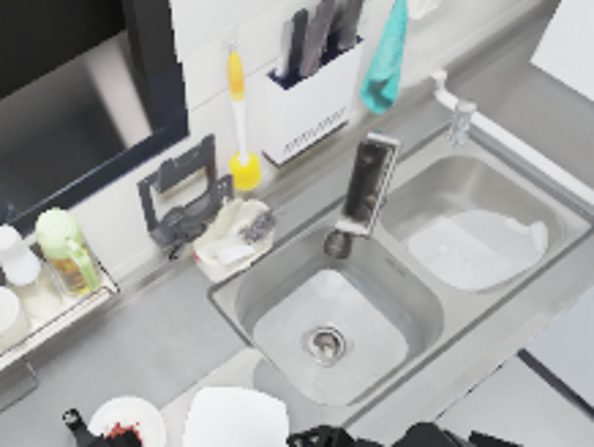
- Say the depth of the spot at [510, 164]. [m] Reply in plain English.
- It's about 1.54 m away.
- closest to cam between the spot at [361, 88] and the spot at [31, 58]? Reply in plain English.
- The spot at [31, 58] is nearer.
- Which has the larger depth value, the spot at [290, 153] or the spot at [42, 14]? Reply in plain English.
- The spot at [290, 153].
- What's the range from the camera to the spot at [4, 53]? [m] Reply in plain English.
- Depth: 1.00 m.
